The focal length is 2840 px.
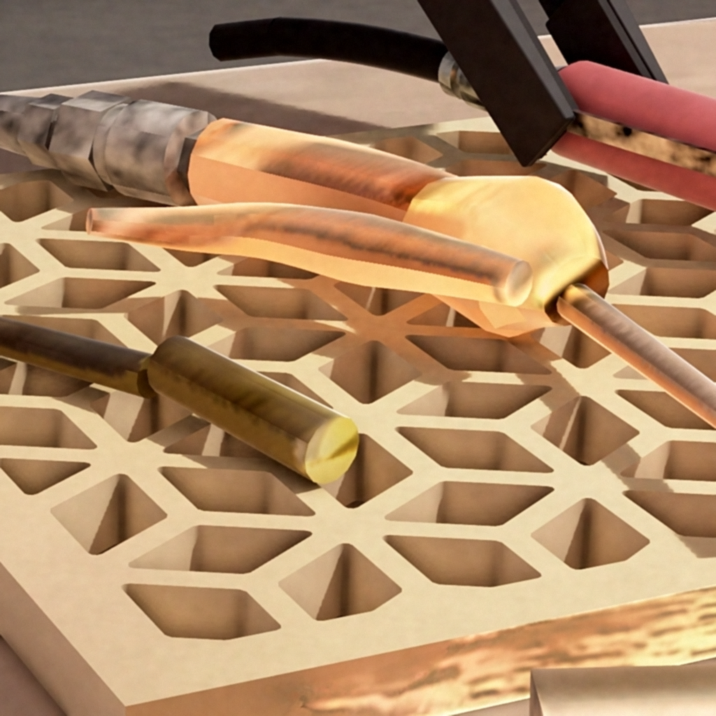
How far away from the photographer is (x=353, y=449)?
0.59 m

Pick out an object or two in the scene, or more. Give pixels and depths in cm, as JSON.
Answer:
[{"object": "orange air blow gun", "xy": [522, 231], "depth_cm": 65.1}, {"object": "yellow cylinder", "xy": [256, 403], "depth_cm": 59.3}]

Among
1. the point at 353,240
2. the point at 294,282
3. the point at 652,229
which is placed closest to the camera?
the point at 353,240

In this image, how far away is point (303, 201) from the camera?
708mm

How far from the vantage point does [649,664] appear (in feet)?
1.81

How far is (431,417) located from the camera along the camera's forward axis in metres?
0.63

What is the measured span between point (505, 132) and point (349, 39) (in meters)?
0.09

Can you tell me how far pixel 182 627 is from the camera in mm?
547

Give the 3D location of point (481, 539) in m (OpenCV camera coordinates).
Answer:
(0.025, 0.036, 0.567)

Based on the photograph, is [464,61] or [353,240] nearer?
[353,240]

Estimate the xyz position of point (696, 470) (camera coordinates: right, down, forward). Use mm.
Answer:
(74, 25, 620)

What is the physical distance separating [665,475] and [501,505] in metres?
0.04

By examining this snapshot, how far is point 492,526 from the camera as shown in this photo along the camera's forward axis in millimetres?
597

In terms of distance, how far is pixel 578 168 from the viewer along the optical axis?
0.80 meters

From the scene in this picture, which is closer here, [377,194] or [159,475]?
[159,475]

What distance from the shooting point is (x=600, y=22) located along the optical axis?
2.555ft

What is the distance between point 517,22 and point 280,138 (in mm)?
80

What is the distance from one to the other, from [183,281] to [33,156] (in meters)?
0.09
